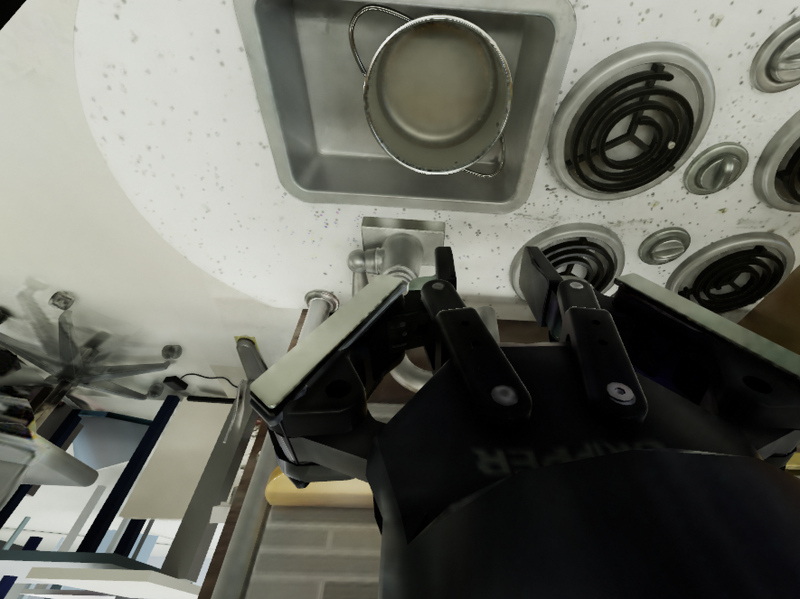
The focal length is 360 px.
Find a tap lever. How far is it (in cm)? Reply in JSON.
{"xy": [354, 261], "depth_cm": 36.8}
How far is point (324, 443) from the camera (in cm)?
8.0
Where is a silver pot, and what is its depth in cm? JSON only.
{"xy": [445, 95], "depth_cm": 36.1}
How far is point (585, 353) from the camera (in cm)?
9.0
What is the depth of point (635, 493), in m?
0.039
